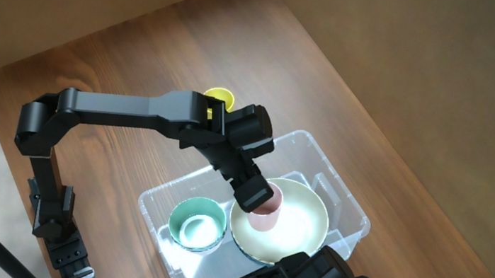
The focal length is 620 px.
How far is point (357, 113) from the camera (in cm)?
150.6
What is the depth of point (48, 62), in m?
1.643
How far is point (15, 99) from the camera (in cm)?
157.9
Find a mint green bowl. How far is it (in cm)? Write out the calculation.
Position in the image: (192, 215)
Edges: (168, 223), (226, 223)
Size in the image = 226 - 168 = 58 px
Real size ≈ 11.9 cm
Distance from the camera = focal length × real size / size in the image = 620 × 11.9 / 58 = 127.2 cm
